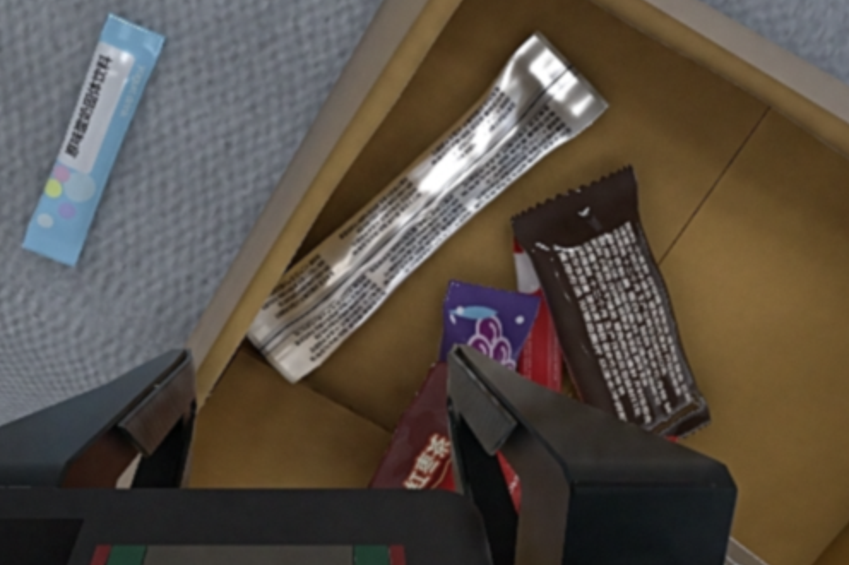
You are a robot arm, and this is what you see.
how wide the light blue stick sachet at 100,95 is? Use a full sentence. To grasp the light blue stick sachet at 100,95, the gripper must open about 21 millimetres.
In three-dimensional space, how far apart are the light blue stick sachet at 100,95 and the dark brown snack pack at 634,375? Use a full sentence. The distance of the light blue stick sachet at 100,95 from the dark brown snack pack at 634,375 is about 222 millimetres.
What's the depth of the dark brown snack pack at 634,375 in this frame? Use a full sentence. The dark brown snack pack at 634,375 lies at roughly 312 millimetres from the camera.
